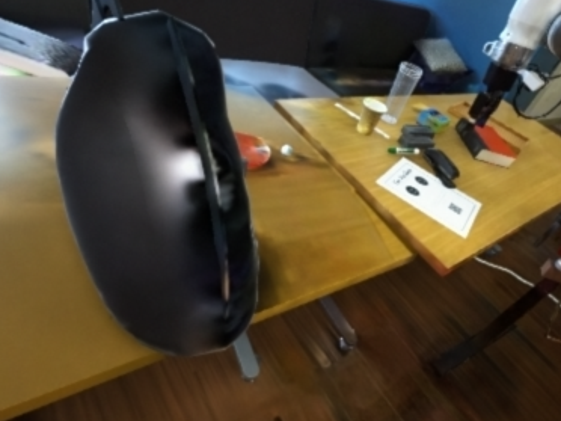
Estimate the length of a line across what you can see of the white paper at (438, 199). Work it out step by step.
Real span: about 28.1 cm
Opposite edges: (389, 169), (473, 221)
Apparent span = sqrt((473 - 389)^2 + (221 - 169)^2) = 99 px
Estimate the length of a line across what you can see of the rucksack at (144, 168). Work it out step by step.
Real span: about 22.4 cm
Opposite edges: (60, 187), (239, 149)
Apparent span = sqrt((239 - 60)^2 + (187 - 149)^2) = 183 px
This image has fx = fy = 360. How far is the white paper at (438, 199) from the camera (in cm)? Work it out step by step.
Distance = focal length * real span / apparent span = 360 * 28.1 / 99 = 102.2 cm
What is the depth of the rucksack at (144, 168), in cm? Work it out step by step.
Distance = focal length * real span / apparent span = 360 * 22.4 / 183 = 44.1 cm
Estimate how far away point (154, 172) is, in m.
0.42
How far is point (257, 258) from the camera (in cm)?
53.4
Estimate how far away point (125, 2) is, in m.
1.58
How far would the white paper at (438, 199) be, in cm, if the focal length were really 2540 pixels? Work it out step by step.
Distance = focal length * real span / apparent span = 2540 * 28.1 / 99 = 720.9 cm
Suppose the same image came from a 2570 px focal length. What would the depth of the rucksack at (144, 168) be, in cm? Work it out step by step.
Distance = focal length * real span / apparent span = 2570 * 22.4 / 183 = 314.6 cm
